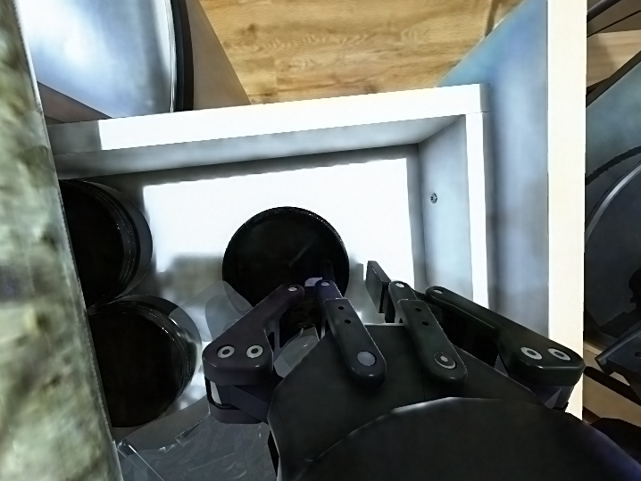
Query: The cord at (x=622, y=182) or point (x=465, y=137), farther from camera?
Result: The cord at (x=622, y=182)
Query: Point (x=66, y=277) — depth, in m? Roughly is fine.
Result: Approx. 0.08 m
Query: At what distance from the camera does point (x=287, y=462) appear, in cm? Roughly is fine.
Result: Approx. 5 cm
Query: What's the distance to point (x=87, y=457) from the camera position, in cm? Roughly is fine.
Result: Approx. 8 cm
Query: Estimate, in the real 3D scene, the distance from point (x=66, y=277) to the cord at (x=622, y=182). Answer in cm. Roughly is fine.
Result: Approx. 32 cm
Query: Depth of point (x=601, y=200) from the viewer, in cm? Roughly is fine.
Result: Approx. 17 cm
